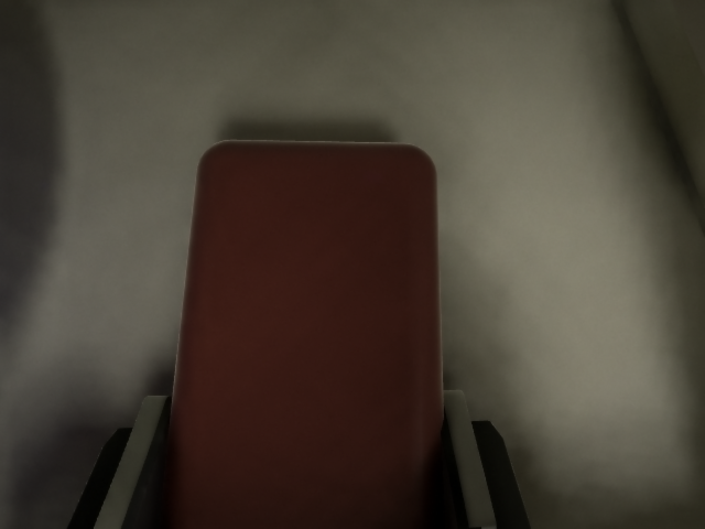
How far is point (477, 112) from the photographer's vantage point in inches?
7.66

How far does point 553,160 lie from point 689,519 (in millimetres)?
105

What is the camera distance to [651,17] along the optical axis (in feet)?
0.634

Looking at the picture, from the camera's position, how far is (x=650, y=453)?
16.4 centimetres

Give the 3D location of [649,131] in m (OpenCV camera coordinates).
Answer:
(0.092, -0.041, 0.194)

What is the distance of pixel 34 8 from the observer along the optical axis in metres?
0.202

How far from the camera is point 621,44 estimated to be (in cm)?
20.4

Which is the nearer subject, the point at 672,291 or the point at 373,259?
the point at 373,259

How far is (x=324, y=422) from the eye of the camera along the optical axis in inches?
4.65

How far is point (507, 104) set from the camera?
0.642ft

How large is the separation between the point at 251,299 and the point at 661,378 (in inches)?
4.60

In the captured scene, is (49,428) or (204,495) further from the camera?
(49,428)

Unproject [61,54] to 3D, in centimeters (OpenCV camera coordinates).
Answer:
(-9.2, -6.6, 19.7)

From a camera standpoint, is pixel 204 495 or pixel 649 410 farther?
pixel 649 410

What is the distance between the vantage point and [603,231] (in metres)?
0.183

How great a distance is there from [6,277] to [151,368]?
50 millimetres

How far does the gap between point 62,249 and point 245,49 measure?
0.084 m
